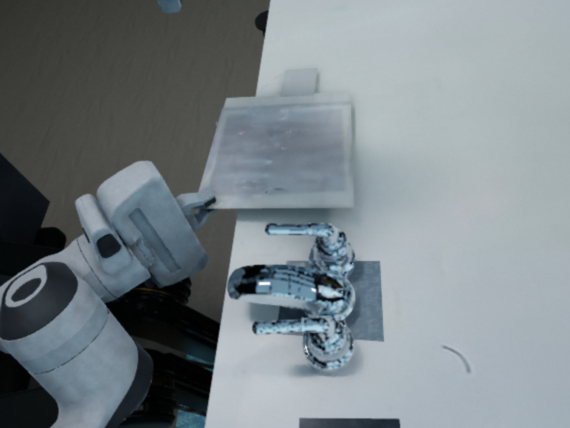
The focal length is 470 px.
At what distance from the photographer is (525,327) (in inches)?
19.32

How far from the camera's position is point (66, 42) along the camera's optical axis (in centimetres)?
207.0

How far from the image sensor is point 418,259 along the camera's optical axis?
1.800 feet

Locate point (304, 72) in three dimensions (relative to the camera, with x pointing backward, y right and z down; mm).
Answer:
(-733, 31, -220)

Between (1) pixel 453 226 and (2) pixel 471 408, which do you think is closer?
(2) pixel 471 408

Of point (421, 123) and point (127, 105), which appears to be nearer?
point (421, 123)

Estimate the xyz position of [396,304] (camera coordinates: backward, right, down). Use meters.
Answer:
(-0.524, 0.125, 0.101)

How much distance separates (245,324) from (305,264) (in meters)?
0.101

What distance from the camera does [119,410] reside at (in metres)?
0.488

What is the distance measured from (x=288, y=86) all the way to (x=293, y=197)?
215 mm

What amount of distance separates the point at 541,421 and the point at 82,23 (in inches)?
90.88

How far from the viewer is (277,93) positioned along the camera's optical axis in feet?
2.395

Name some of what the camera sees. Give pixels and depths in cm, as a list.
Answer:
- thin square sheet (292,143): 64.7 cm
- chrome faucet handle (327,333): 44.1 cm

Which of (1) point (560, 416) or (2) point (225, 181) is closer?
(1) point (560, 416)

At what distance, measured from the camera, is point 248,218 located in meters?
0.614

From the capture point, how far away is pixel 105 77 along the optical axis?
74.90 inches

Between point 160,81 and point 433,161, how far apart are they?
1468 mm

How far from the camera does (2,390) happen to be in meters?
0.814
